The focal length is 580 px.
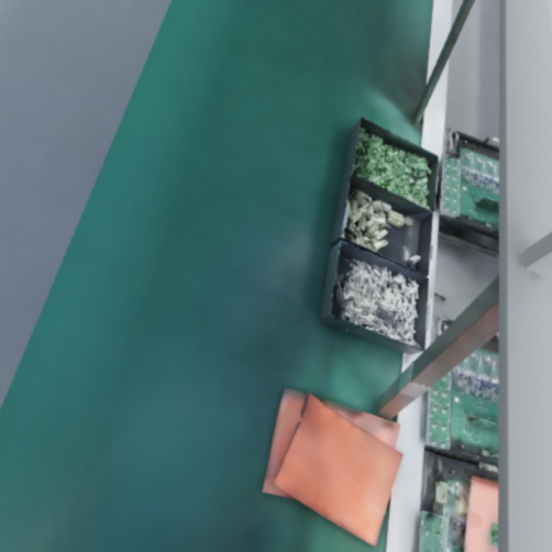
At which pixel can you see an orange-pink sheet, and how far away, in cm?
[322, 448], 99.1 cm

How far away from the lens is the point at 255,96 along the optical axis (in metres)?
1.25

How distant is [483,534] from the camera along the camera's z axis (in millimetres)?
1042

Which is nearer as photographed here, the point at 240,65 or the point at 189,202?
the point at 189,202

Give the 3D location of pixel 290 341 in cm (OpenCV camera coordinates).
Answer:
(2.6, 11.8, 104.6)

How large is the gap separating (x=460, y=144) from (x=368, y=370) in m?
0.69

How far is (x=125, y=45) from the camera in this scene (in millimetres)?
2187

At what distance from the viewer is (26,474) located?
32.39 inches

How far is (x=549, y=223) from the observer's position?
633 millimetres

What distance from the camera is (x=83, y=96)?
2.04m

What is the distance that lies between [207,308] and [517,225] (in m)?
0.56

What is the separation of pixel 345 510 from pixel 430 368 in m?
0.32

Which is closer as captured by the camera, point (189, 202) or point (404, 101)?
point (189, 202)

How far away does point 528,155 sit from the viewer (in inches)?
26.35

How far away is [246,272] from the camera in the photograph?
1067 mm

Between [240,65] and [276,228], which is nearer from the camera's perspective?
[276,228]

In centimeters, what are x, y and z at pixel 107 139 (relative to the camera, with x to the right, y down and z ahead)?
(-58.6, -47.5, 199.0)

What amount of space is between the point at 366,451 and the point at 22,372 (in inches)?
23.23
